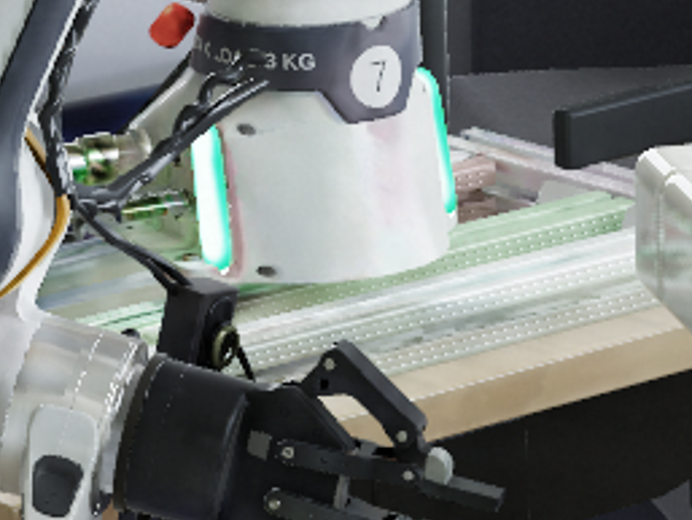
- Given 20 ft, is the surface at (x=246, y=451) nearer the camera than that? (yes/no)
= yes
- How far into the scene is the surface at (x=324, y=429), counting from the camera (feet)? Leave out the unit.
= 8.4
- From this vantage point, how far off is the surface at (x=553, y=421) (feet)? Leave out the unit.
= 9.9
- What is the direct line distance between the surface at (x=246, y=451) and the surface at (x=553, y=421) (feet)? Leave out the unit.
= 1.5
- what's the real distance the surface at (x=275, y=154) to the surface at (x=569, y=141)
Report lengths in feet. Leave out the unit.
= 1.0
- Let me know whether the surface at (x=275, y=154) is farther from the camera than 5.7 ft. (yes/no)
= yes
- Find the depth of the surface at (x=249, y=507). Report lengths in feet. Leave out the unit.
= 8.5
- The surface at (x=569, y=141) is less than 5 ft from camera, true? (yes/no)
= no
